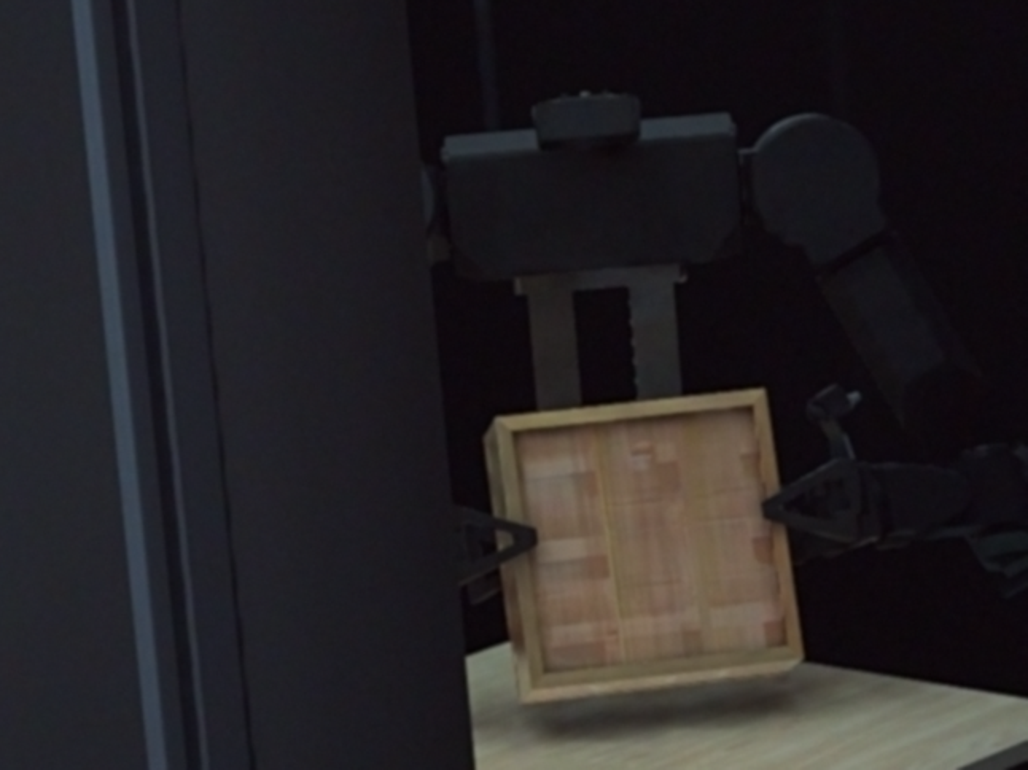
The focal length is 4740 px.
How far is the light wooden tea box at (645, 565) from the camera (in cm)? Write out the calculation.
Real size ~ 23.7 cm
Edge pixels: (625, 404), (661, 688)
Size in pixels = sqrt((661 - 625)**2 + (688 - 404)**2) = 286 px
Distance = focal length * real size / size in pixels = 4740 * 23.7 / 286 = 392.8 cm
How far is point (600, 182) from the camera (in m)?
4.239
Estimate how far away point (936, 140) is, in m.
5.001
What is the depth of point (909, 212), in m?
5.051
